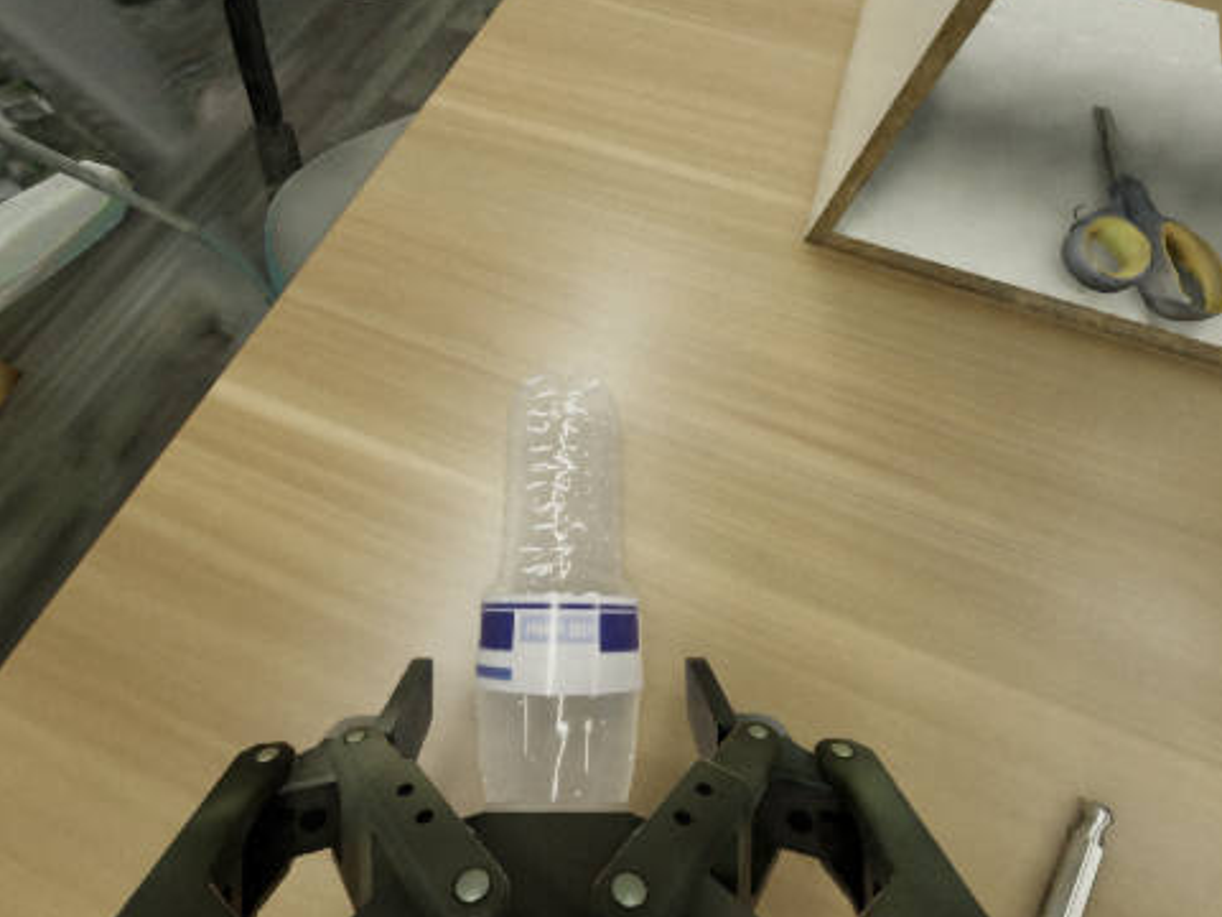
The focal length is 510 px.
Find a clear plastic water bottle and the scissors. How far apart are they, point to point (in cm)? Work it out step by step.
Clear plastic water bottle: pixel (581, 653), depth ≈ 18.1 cm
Scissors: pixel (1146, 261), depth ≈ 30.1 cm
Gap in the image plane ≈ 38.1 cm
Depth gap = 30.1 - 18.1 = 12.0 cm
Straight-line distance = √(gap in the image plane² + depth gap²) = √(38.1² + 12.0²) = 39.9 cm
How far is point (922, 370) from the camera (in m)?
0.31
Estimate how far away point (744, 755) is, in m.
0.12
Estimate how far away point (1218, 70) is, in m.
0.41
